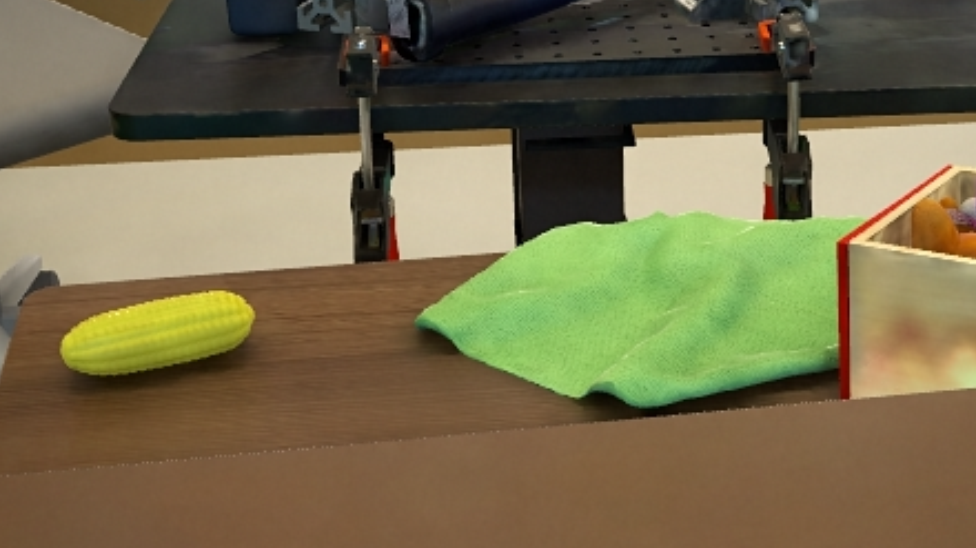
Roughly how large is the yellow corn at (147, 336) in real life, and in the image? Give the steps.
True size: about 9.4 cm
Edge pixels: (62, 357), (252, 311)
Size in the image = sqrt((252 - 62)^2 + (357 - 311)^2) = 195 px
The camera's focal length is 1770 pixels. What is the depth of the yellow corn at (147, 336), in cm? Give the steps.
Depth = focal length * true size / size in the image = 1770 * 9.4 / 195 = 85.3 cm
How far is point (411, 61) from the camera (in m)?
1.126
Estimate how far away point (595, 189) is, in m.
1.213
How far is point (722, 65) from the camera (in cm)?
113.1
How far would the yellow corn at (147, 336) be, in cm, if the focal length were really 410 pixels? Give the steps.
Depth = focal length * true size / size in the image = 410 * 9.4 / 195 = 19.8 cm
